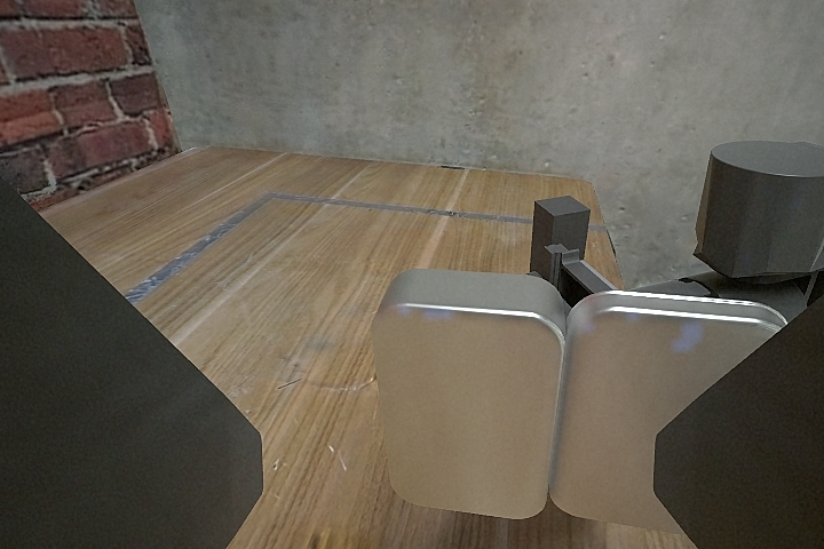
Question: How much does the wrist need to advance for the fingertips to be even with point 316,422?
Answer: About 0.243 metres along the axis.

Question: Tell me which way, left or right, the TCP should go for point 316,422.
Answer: That's left.

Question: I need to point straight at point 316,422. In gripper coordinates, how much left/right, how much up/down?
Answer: Move 0.090 metres left and 0.095 metres down.

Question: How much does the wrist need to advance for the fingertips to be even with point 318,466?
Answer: 0.209 metres forward.

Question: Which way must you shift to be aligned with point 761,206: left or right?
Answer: Confirmed: right.

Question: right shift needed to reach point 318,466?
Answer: nope

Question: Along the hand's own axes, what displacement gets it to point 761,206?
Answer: The gripper should go 0.139 metres right, 0.051 metres up and 0.131 metres forward.

